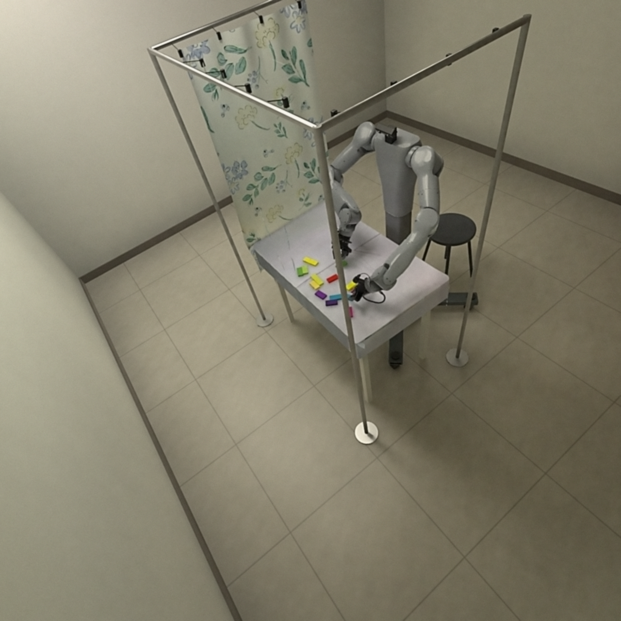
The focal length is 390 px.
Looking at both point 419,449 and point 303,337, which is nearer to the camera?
point 419,449

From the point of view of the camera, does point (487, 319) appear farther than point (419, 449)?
Yes

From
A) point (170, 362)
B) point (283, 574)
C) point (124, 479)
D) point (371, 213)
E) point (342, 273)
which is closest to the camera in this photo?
point (342, 273)

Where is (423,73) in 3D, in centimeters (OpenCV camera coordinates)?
(29.1, -60.9, 100.8)

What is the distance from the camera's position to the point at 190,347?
2.94 meters

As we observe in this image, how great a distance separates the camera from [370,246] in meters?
2.21

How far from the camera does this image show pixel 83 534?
1.11 metres

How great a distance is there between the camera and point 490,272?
2900mm

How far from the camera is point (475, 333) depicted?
2.60 meters

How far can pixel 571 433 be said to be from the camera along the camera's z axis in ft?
6.89

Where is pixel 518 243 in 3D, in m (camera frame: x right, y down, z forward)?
(1.606, -0.519, 3.036)

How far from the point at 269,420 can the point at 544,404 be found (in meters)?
1.60

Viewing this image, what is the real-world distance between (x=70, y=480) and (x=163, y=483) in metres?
0.93

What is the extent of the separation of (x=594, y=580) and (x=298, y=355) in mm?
1876

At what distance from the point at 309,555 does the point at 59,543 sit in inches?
51.71

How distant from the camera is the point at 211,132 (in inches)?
73.87

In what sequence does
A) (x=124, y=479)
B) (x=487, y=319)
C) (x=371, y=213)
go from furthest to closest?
(x=371, y=213) > (x=487, y=319) > (x=124, y=479)

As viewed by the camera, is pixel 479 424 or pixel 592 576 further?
pixel 479 424

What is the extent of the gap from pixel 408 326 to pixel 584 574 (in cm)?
153.5

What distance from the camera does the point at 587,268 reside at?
2.77m

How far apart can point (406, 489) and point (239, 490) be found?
0.92 m

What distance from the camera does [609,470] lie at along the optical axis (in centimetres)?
196.3

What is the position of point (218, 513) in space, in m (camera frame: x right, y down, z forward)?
(-0.504, 1.113, 2.155)
